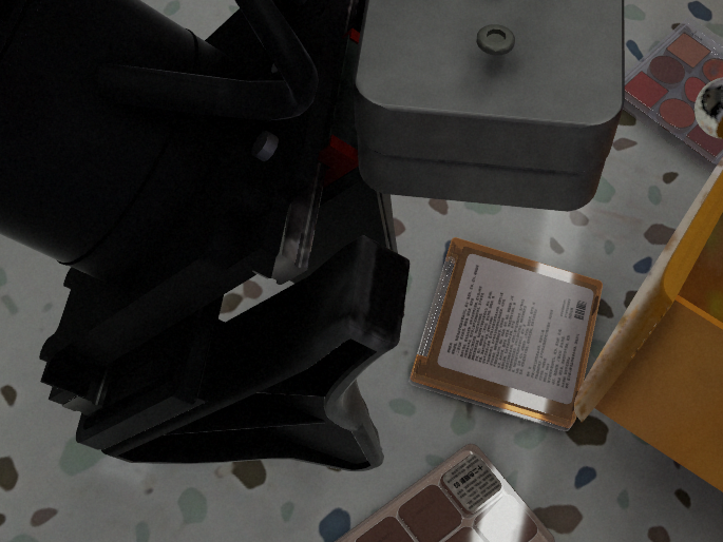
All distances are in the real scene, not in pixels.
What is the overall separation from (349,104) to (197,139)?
31 millimetres

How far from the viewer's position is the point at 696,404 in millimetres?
284

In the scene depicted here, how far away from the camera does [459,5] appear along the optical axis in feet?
0.540

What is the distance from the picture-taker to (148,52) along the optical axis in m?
0.202

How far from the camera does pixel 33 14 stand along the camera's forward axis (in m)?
0.189

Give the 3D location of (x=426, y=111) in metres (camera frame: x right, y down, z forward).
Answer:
(0.010, -0.024, 0.154)

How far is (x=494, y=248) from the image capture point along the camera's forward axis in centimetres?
46.8

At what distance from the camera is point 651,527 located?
1.330ft

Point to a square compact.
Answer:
(515, 315)

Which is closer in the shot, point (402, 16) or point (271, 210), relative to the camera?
point (402, 16)

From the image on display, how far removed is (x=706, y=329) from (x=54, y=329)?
275 mm

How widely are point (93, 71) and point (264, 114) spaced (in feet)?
0.112

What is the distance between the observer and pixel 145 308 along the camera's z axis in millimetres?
210

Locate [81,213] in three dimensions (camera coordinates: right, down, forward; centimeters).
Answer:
(-5.4, -1.1, 20.2)

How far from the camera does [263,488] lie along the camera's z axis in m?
0.401

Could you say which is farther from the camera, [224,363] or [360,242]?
[224,363]

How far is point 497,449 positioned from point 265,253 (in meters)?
0.255

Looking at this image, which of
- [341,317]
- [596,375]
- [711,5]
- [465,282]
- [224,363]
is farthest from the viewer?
[711,5]
